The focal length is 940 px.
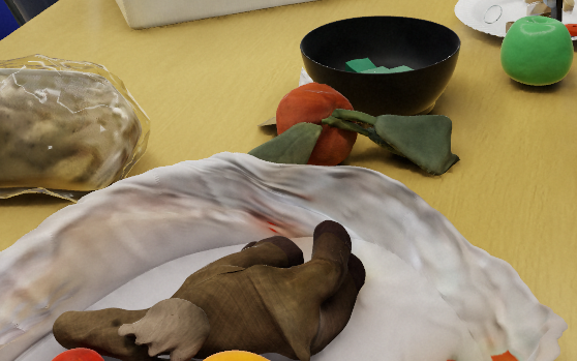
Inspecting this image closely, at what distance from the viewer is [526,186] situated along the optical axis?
84.5cm

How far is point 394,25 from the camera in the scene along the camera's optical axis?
106.5 cm

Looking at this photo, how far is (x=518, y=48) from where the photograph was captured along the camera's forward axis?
3.298 ft

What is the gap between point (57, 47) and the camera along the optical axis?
122.0 cm

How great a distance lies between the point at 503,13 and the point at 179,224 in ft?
2.20

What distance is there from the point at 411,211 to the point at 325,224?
85 mm

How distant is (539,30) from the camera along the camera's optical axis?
1.00m

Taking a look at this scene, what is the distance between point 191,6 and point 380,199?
60.2cm

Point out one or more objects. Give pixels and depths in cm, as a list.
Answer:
- green fruit [538, 48]: 99.5 cm
- plush vegetable [306, 140]: 85.7 cm
- brown plush moose [304, 296]: 63.8 cm

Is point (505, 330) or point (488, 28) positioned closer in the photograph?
point (505, 330)

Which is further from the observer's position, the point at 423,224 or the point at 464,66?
the point at 464,66

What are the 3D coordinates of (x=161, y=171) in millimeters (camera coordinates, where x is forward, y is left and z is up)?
(727, 98, 7)

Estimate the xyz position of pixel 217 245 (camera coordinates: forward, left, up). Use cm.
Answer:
(76.0, 5.7, -5.3)

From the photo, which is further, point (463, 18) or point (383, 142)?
point (463, 18)

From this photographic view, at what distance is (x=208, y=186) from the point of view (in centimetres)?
74.1

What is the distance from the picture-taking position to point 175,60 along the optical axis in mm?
1158

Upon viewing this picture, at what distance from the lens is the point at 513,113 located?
98.0 centimetres

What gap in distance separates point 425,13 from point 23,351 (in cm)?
78.8
